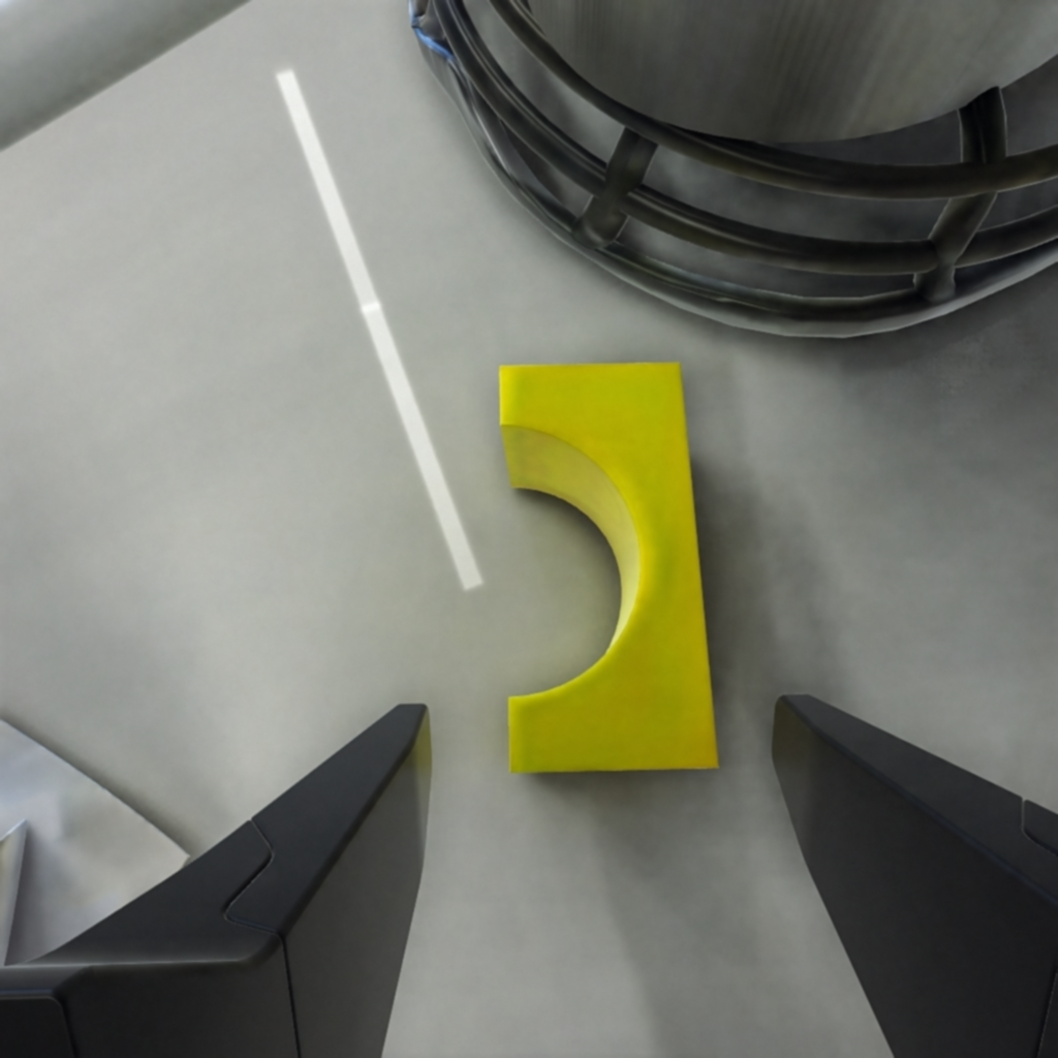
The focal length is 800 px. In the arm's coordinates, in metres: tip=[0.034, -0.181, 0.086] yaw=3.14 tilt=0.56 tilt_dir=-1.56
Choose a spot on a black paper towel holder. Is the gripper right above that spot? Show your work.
Black paper towel holder: pixel (1007, 247)
Going straight down, the gripper lands at: (586, 736)
Offset right in the picture ≈ 0.076 m
Offset up in the picture ≈ 0.081 m
Picture right, in the arm's axes = (cos(yaw), sin(yaw)) = (cos(3.14), sin(3.14)) = (-1.000, 0.002)
Picture up, in the arm's axes = (-sin(yaw), cos(yaw)) = (-0.002, -1.000)
Move = offset right × picture right + offset up × picture up = 0.076 × (-1.000, 0.002) + 0.081 × (-0.002, -1.000) = (-0.076, -0.081) m
New position = tip + move = (0.034, -0.181) + (-0.076, -0.081) = (-0.042, -0.262) m
Distance to move = √((-0.076)² + (-0.081)²) = 0.111 m
Lined up (within 0.02 m)? 0.111 ≥ 0.02, so no
